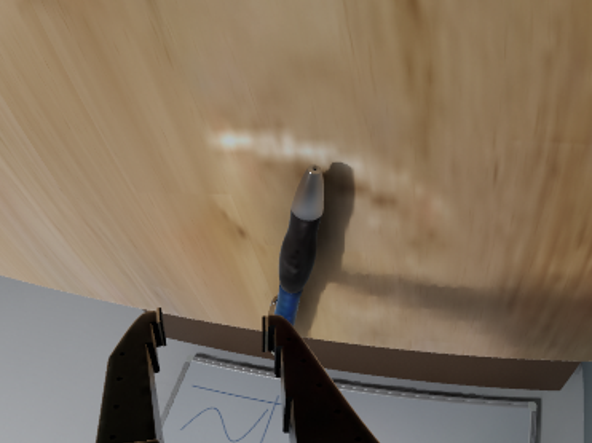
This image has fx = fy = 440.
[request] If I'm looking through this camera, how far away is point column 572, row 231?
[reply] ~12.3 cm.
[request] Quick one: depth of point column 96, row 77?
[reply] ~12.9 cm.
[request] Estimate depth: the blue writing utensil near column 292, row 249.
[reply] ~14.7 cm.
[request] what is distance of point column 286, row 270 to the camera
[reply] ~15.6 cm.
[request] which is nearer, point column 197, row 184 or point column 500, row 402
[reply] Point column 197, row 184.
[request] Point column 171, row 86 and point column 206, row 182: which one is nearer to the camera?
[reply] Point column 171, row 86.
